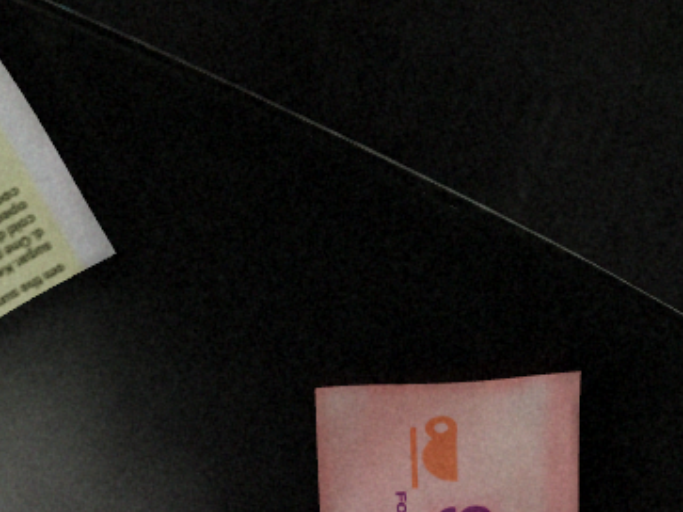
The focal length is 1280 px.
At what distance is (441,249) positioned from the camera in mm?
169

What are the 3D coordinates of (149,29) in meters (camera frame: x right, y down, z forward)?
(-0.169, -0.199, 1.121)

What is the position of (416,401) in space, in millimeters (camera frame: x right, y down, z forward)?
(10, 19, 169)

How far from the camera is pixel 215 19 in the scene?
112.6 cm

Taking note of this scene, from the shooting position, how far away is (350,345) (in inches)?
6.69

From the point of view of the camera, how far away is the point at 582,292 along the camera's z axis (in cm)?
17.2

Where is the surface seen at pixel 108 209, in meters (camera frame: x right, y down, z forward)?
(-0.030, -0.006, 0.163)

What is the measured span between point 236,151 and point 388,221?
2.2cm

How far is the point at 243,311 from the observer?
0.167 meters

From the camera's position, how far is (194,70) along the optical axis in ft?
0.531

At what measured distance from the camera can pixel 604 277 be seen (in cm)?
17.2

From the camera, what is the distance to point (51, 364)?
16.6cm

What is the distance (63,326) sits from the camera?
6.50 inches
